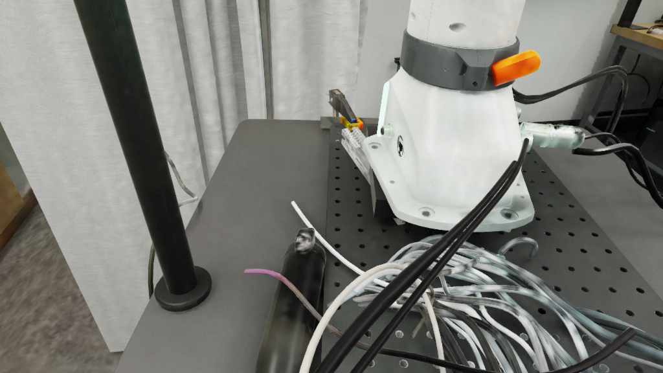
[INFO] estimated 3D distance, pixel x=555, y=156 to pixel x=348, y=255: 40 cm
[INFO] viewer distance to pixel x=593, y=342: 31 cm
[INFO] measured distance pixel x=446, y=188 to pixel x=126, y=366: 31 cm
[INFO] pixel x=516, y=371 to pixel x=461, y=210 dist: 15 cm
